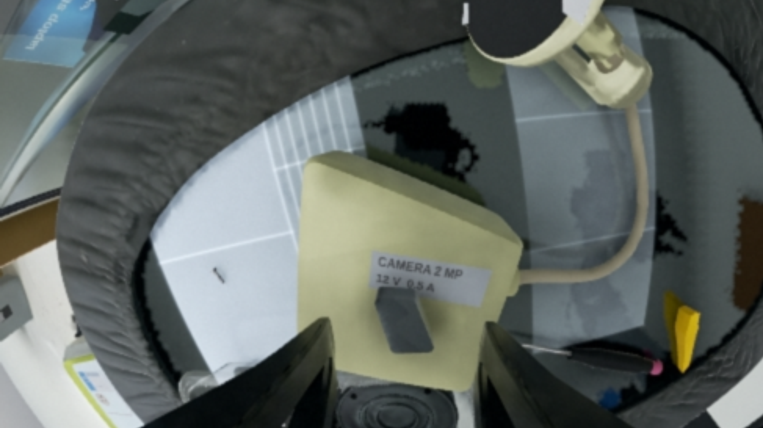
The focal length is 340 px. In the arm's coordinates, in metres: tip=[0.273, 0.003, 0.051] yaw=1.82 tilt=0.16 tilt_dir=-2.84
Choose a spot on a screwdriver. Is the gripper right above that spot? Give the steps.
Screwdriver: pixel (627, 366)
Spot straight below the gripper: (405, 322)
Error right in the image ≈ 0.145 m
Error up in the image ≈ -0.072 m
Image right, in the arm's axes = (cos(yaw), sin(yaw)) = (cos(1.82), sin(1.82)) = (-0.247, 0.969)
Image up, in the arm's axes = (-sin(yaw), cos(yaw)) = (-0.969, -0.247)
Move = error right * image right + error up * image up = 0.145 * (-0.247, 0.969) + (-0.072) * (-0.969, -0.247) = (0.034, 0.158) m
Goal = tip + move = (0.273, 0.003) + (0.034, 0.158) = (0.307, 0.161) m
Length of the move = sqrt(0.034^2 + 0.158^2) = 0.162 m
Lined up (within 0.02 m)? 0.162 >= 0.02, so no
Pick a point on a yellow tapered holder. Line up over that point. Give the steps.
Yellow tapered holder: pixel (683, 326)
Spot straight below the gripper: (405, 322)
Error right in the image ≈ 0.188 m
Error up in the image ≈ -0.047 m
Image right, in the arm's axes = (cos(yaw), sin(yaw)) = (cos(1.82), sin(1.82)) = (-0.247, 0.969)
Image up, in the arm's axes = (-sin(yaw), cos(yaw)) = (-0.969, -0.247)
Move = error right * image right + error up * image up = 0.188 * (-0.247, 0.969) + (-0.047) * (-0.969, -0.247) = (-0.001, 0.194) m
Goal = tip + move = (0.273, 0.003) + (-0.001, 0.194) = (0.272, 0.197) m
Length of the move = sqrt((-0.001)^2 + 0.194^2) = 0.194 m
Lined up to begin with (within 0.02 m)? 0.194 >= 0.02, so no
